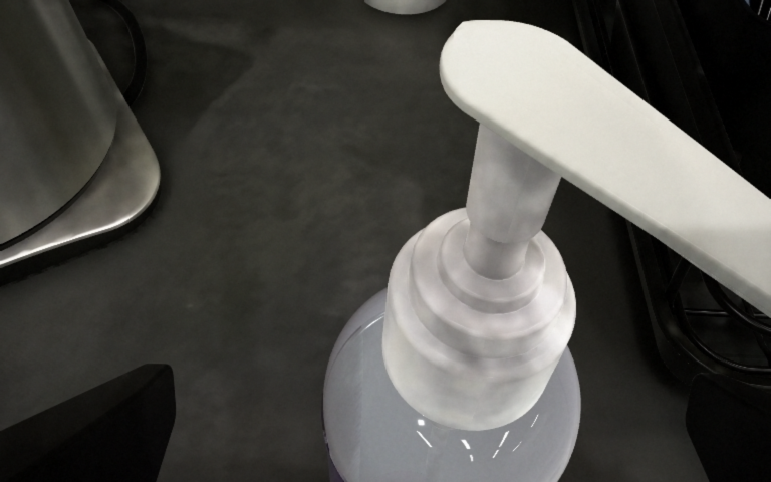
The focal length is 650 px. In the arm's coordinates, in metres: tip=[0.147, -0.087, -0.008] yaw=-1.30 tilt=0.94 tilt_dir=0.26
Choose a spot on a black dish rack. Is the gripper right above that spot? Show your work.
Black dish rack: pixel (714, 125)
Going straight down, the gripper lands at: (424, 431)
Offset right in the image ≈ 0.086 m
Offset up in the image ≈ 0.094 m
Image right, in the arm's axes = (cos(yaw), sin(yaw)) = (cos(-1.30), sin(-1.30)) = (0.267, -0.964)
Image up, in the arm's axes = (-sin(yaw), cos(yaw)) = (0.964, 0.267)
Move = offset right * image right + offset up * image up = 0.086 * (0.267, -0.964) + 0.094 * (0.964, 0.267) = (0.114, -0.058) m
Target = tip + move = (0.147, -0.087) + (0.114, -0.058) = (0.261, -0.145) m
Distance to move = sqrt(0.114^2 + (-0.058)^2) = 0.128 m
Lined up (within 0.02 m)? 0.128 >= 0.02, so no
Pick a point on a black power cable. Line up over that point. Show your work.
Black power cable: pixel (134, 94)
Going straight down, the gripper lands at: (424, 431)
Offset right in the image ≈ -0.142 m
Offset up in the image ≈ 0.231 m
Image right, in the arm's axes = (cos(yaw), sin(yaw)) = (cos(-1.30), sin(-1.30)) = (0.267, -0.964)
Image up, in the arm's axes = (-sin(yaw), cos(yaw)) = (0.964, 0.267)
Move = offset right * image right + offset up * image up = -0.142 * (0.267, -0.964) + 0.231 * (0.964, 0.267) = (0.185, 0.199) m
Target = tip + move = (0.147, -0.087) + (0.185, 0.199) = (0.332, 0.112) m
Distance to move = sqrt(0.185^2 + 0.199^2) = 0.272 m
Lined up to begin with (within 0.02 m)? 0.272 >= 0.02, so no
